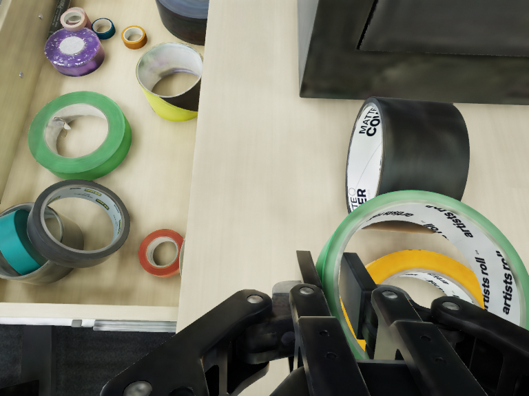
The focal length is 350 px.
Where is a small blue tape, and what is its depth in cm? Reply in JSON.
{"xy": [109, 33], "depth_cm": 51.4}
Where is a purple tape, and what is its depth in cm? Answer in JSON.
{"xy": [77, 47], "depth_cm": 48.6}
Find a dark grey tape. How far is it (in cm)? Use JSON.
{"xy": [45, 244], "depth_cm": 33.6}
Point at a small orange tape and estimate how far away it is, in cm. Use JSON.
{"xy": [139, 29], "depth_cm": 51.4}
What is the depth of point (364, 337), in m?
0.130
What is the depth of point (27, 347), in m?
0.948
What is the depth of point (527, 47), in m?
0.244
